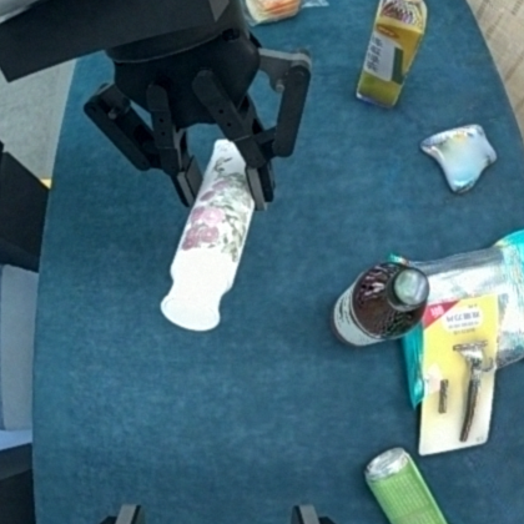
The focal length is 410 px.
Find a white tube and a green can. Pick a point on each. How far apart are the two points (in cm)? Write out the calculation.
White tube: pixel (210, 257), depth ≈ 21.6 cm
Green can: pixel (414, 500), depth ≈ 34.7 cm
Offset in the image plane ≈ 32.6 cm
Depth offset = 34.7 - 21.6 = 13.1 cm
Straight-line distance = sqrt(offset in the image plane^2 + depth offset^2) = sqrt(32.6^2 + 13.1^2) = 35.1 cm
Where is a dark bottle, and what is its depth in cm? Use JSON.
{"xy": [372, 321], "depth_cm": 30.7}
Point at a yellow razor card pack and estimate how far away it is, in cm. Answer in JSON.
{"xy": [469, 359], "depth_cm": 37.9}
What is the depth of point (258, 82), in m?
0.55
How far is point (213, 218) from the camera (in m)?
0.23
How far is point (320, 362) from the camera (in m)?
0.45
